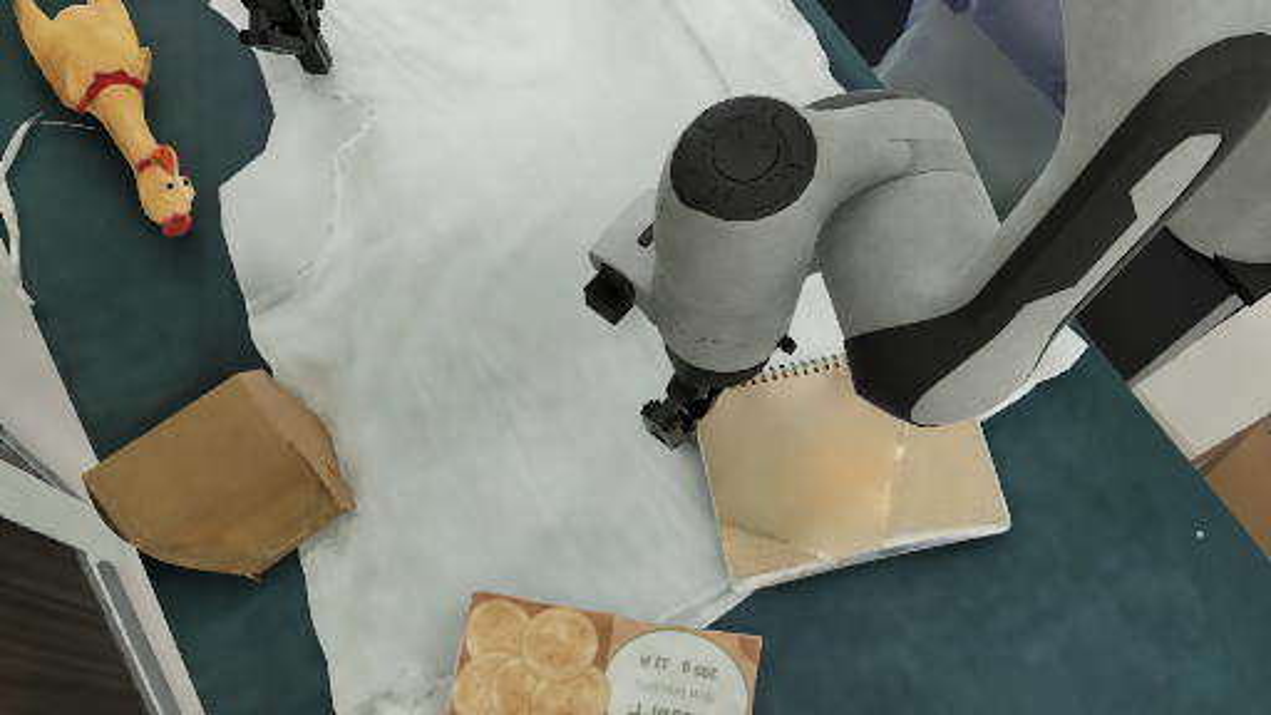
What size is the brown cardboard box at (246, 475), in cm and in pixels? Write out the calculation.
True span ≈ 15.3 cm
Edges: (139, 548), (324, 424)
Apparent span = √((324 − 139)² + (548 − 424)²) = 223 px
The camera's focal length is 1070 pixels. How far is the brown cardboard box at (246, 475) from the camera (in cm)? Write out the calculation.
Depth = focal length × true span / apparent span = 1070 × 15.3 / 223 = 73.4 cm
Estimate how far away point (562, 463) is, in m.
0.815
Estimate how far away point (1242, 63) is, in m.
0.387
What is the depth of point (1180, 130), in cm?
40.2
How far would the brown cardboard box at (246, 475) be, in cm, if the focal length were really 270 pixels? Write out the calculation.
Depth = focal length × true span / apparent span = 270 × 15.3 / 223 = 18.5 cm
